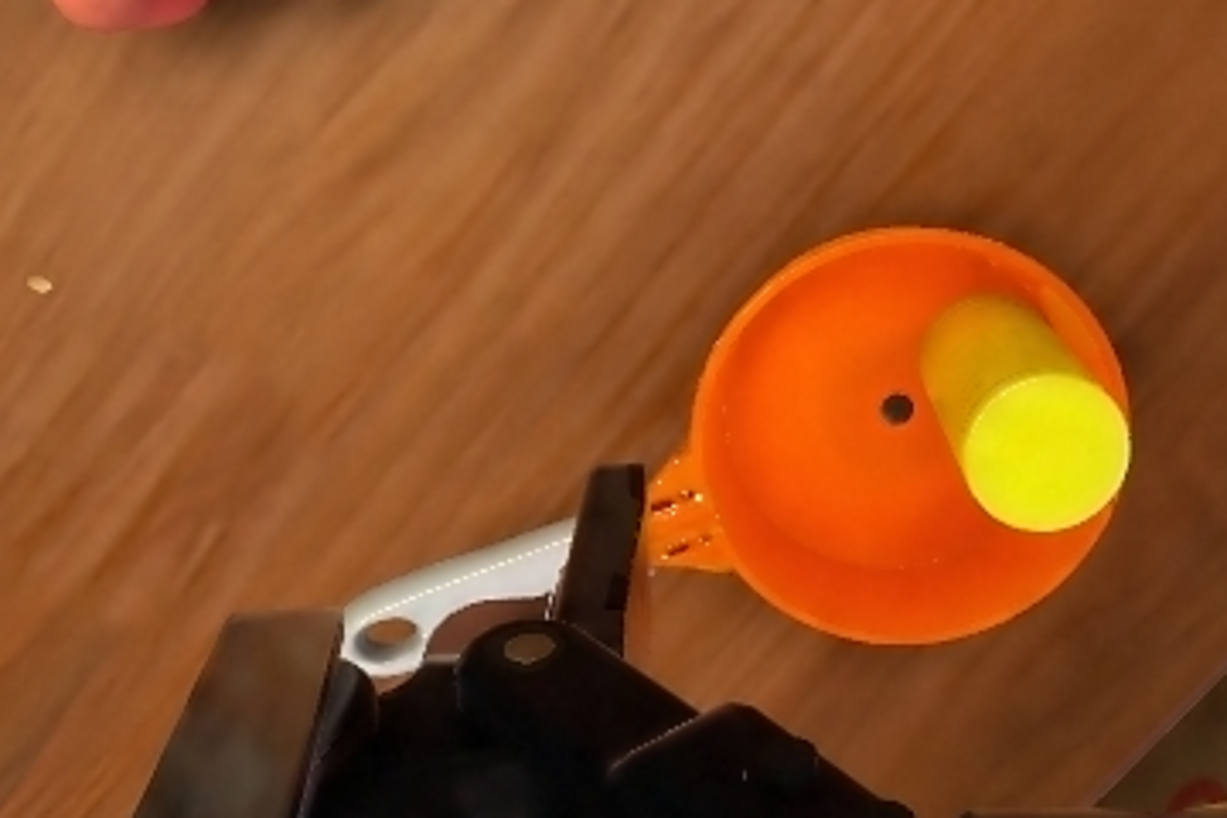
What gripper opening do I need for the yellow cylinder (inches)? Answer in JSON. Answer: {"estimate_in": 1.1}
